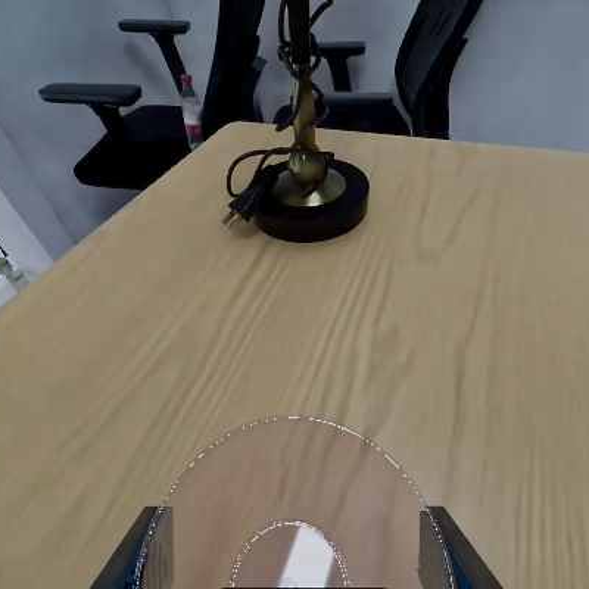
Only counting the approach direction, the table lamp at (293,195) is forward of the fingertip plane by twenty-six centimetres.
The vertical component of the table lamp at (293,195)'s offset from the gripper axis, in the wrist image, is seventeen centimetres up.
